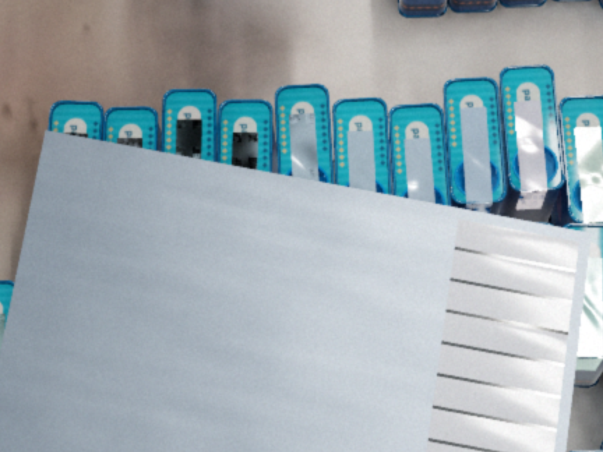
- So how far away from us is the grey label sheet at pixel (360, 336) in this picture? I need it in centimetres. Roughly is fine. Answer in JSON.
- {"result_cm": 100}
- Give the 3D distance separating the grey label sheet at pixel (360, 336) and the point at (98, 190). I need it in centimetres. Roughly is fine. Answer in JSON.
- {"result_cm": 18}
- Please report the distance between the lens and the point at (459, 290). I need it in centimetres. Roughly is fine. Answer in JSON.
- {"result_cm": 100}
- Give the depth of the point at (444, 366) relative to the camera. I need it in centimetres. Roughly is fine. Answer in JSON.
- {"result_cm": 99}
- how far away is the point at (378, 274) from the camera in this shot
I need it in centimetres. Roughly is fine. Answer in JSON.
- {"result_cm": 101}
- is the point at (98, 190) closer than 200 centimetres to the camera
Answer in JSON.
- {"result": true}
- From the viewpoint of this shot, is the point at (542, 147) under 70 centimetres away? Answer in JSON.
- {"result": false}
